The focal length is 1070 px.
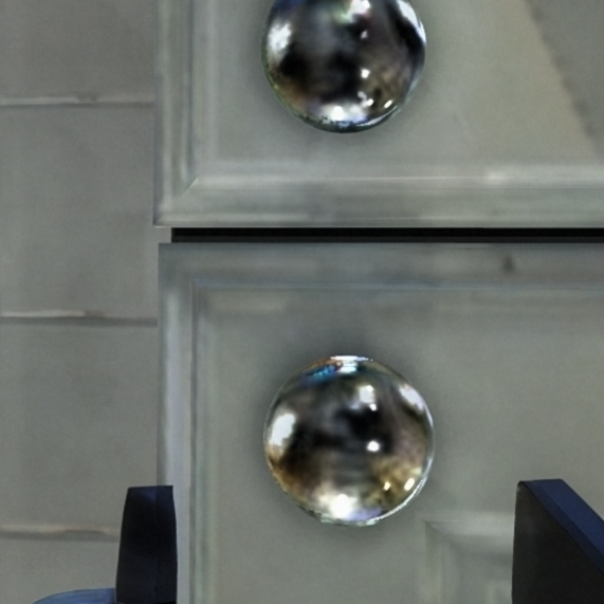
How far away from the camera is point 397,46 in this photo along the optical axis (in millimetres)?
205

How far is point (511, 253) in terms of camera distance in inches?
9.21

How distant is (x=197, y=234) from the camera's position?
25.1 cm

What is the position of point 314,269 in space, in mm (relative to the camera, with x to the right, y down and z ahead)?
(3, -7, 235)

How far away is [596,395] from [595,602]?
0.094 m

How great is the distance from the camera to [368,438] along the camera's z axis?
20.7 centimetres

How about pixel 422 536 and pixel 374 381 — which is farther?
pixel 422 536

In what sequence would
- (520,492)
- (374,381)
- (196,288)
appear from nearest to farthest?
(520,492), (374,381), (196,288)

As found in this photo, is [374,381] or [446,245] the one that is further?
[446,245]

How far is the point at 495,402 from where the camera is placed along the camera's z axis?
231 millimetres

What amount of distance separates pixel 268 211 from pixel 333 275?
2.0 cm

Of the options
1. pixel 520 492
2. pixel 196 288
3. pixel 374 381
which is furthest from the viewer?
pixel 196 288

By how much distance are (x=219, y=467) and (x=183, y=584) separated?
0.093 ft

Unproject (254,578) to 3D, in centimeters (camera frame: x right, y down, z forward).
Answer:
(-1.0, 5.9, 23.5)

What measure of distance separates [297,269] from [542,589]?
0.097m

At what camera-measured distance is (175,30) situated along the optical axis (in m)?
0.233

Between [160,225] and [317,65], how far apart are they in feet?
0.186

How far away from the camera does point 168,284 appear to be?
237 mm

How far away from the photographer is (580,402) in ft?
0.756

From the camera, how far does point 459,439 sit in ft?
0.761

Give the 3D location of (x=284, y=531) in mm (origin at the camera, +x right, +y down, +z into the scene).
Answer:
(-4, 49, 235)

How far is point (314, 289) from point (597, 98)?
71 millimetres
